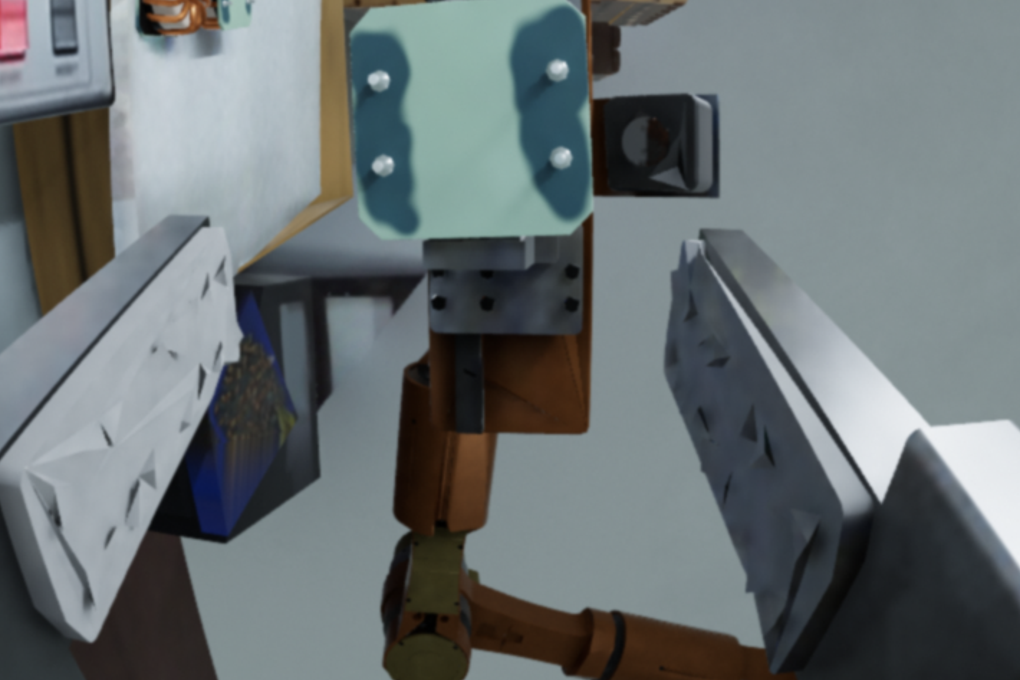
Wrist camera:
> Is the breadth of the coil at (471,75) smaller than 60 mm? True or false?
true
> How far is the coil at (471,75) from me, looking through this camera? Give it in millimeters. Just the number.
109
